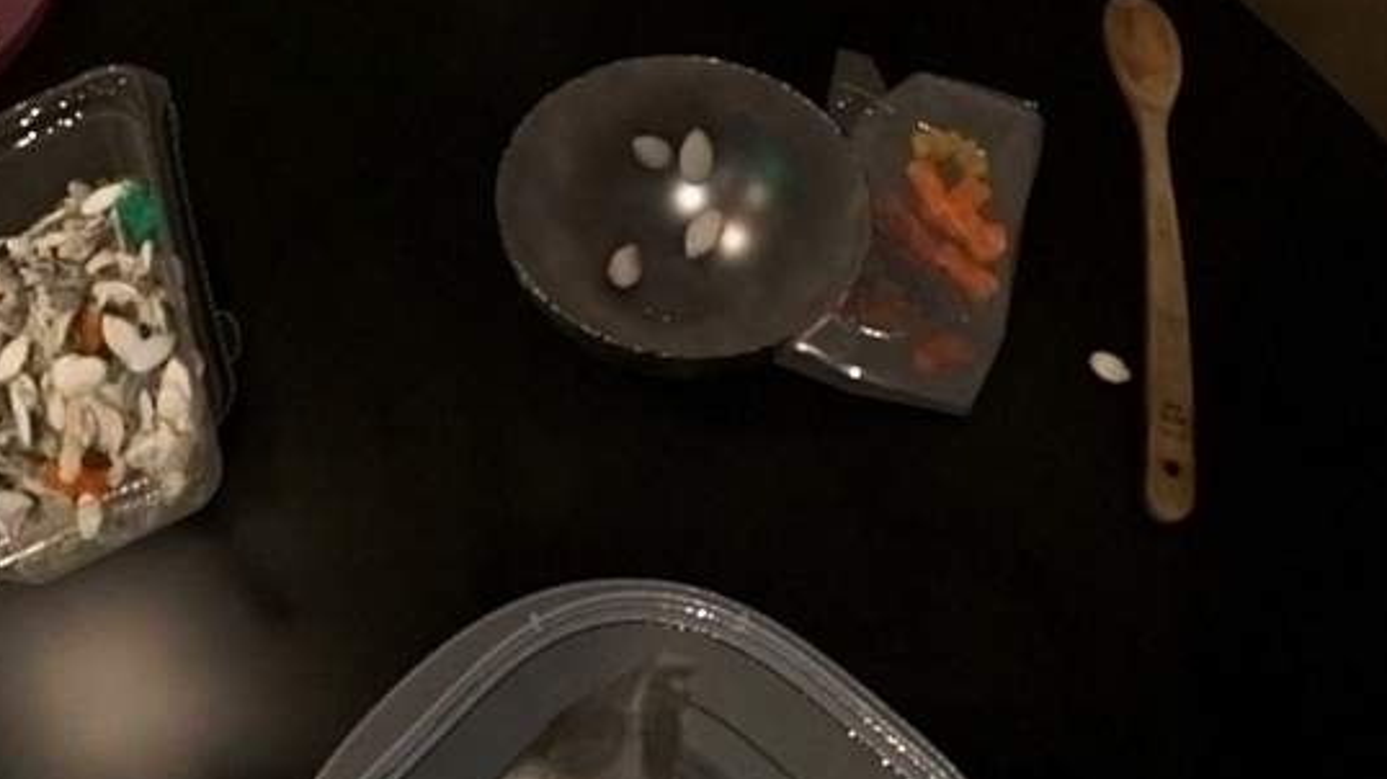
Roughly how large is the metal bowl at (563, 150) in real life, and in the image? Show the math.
Actual size ~ 12.5 cm
Edge pixels: (497, 217), (873, 217)
Size in pixels = 873 - 497 = 376 px
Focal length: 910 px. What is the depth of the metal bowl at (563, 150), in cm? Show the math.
Distance = focal length * actual size / size in pixels = 910 * 12.5 / 376 = 30.3 cm
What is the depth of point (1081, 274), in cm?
35.3
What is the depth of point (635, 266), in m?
0.334
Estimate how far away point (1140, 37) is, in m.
0.409
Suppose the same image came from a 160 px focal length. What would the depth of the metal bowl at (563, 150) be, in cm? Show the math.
Distance = focal length * actual size / size in pixels = 160 * 12.5 / 376 = 5.3 cm
